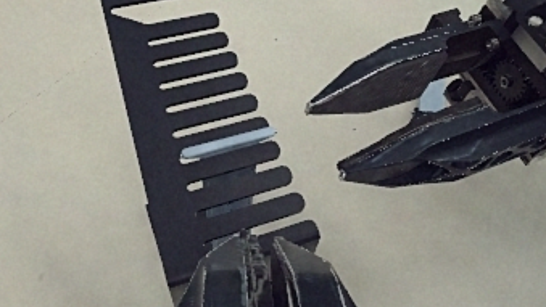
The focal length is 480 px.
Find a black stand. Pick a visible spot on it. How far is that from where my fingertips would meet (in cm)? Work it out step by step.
Where the fingertips would meet: pixel (260, 245), depth ≈ 10.6 cm
Black stand: pixel (166, 212), depth ≈ 14.3 cm
Forward = object depth − fingertip depth = 14.3 − 10.6 = 3.7 cm
Right of the fingertips ≈ -2.6 cm
Down from the fingertips ≈ -0.5 cm
Distance = √(forward² + right² + down²) = √(3.7² + (-2.6)² + (-0.5)²) = 4.5 cm
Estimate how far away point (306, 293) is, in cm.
7.1
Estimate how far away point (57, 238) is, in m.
0.322
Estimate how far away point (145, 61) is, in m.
0.167
